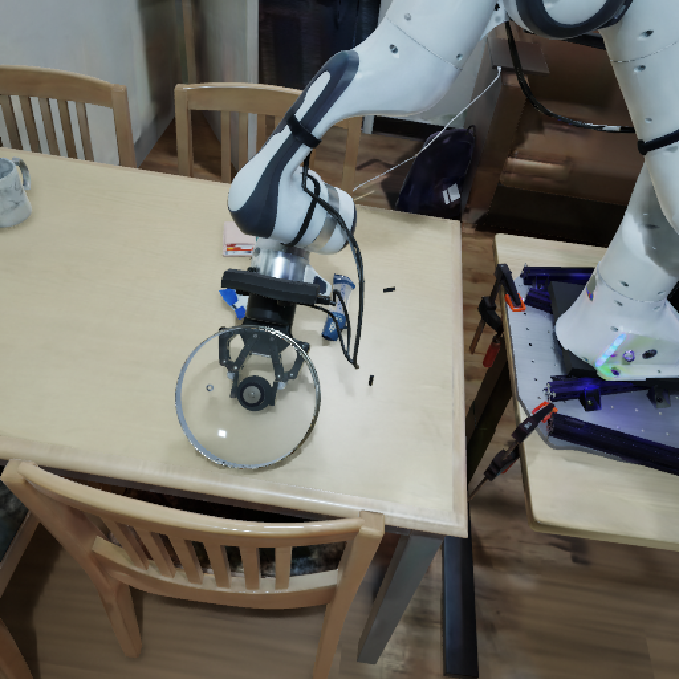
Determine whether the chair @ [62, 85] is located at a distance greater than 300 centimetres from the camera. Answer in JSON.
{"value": false}
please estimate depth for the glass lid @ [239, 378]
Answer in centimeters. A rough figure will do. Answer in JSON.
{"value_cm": 87}
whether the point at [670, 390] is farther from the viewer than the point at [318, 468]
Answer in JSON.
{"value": true}
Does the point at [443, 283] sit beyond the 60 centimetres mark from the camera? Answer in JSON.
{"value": true}
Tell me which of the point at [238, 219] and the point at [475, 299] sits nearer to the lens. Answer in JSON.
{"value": "point at [238, 219]"}
